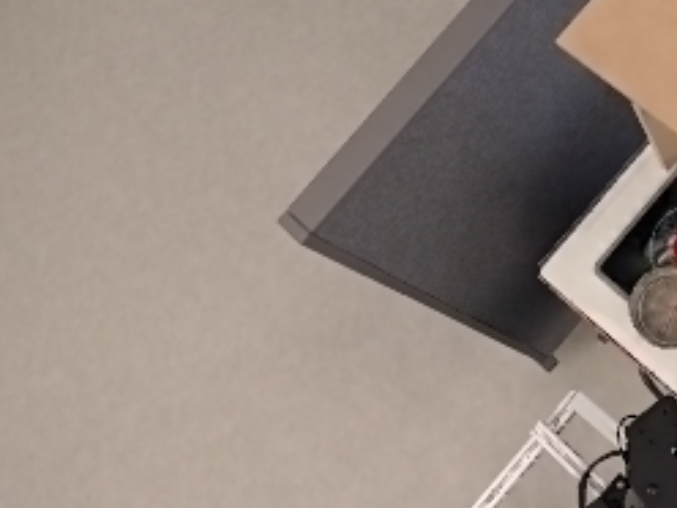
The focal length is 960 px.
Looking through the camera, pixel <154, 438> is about 2.22 m away.
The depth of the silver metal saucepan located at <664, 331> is 1.11 m.
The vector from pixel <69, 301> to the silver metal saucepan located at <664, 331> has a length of 1.61 m.
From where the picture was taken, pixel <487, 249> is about 1.40 m away.
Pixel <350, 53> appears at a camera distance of 2.22 m.
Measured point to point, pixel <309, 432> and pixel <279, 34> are 0.92 m apart.
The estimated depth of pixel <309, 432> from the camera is 2.06 m.
